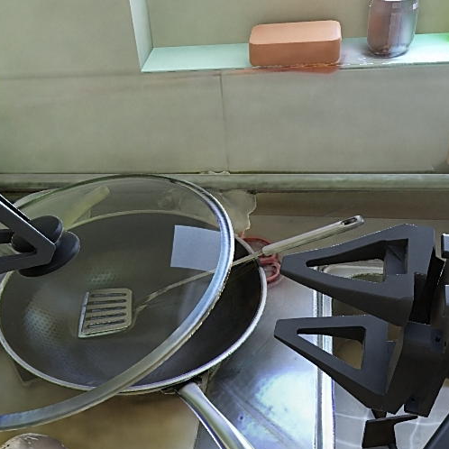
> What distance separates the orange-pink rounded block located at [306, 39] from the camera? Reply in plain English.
The camera's distance to the orange-pink rounded block located at [306, 39] comes out to 29.5 inches.
